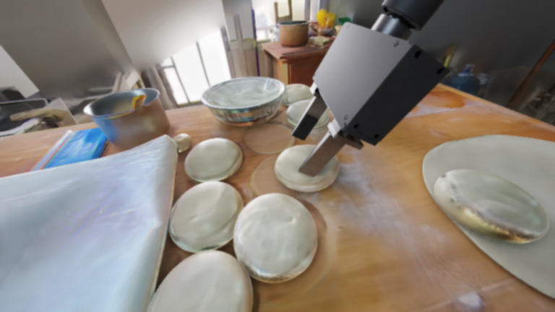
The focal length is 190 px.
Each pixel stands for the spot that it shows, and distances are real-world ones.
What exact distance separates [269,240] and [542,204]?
36.2 cm

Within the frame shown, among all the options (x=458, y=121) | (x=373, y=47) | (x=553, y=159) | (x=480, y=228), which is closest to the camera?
(x=373, y=47)

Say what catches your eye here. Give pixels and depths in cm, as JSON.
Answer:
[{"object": "steel flour bowl", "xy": [248, 93], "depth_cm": 52.0}]

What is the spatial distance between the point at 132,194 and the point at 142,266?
10.4 cm

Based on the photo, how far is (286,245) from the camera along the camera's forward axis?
20.3 centimetres

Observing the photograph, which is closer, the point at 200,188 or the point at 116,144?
the point at 200,188

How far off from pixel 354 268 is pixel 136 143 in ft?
1.491

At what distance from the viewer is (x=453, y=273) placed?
0.204 m

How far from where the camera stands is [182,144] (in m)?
0.388

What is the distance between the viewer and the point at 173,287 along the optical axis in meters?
0.179

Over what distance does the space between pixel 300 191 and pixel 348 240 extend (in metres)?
0.094

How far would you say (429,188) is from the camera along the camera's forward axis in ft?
0.931

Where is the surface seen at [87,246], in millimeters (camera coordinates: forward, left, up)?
(203, 199, -95)

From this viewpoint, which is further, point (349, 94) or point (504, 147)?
point (504, 147)

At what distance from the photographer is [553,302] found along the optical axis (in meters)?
0.181

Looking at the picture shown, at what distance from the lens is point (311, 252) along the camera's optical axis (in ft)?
0.684

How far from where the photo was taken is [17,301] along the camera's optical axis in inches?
6.45

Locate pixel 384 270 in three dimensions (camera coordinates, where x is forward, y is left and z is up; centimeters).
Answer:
(20.9, -11.5, -12.4)
